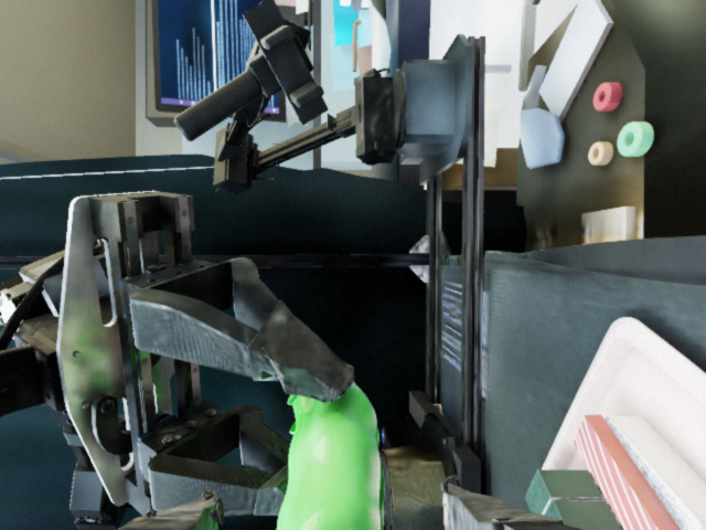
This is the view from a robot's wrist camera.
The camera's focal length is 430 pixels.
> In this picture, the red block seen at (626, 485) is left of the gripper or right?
Right.
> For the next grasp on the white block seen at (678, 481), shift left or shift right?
Right.
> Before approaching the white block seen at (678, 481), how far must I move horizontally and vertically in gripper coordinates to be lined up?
Right 182 mm, down 59 mm.
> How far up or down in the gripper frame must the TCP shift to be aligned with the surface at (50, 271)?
Up 51 mm.
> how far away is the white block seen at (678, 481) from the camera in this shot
220 mm.
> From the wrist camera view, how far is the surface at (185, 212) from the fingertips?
126 mm.
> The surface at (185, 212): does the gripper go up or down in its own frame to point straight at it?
Up.
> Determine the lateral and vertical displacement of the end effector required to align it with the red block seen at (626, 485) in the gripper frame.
Right 161 mm, down 66 mm.
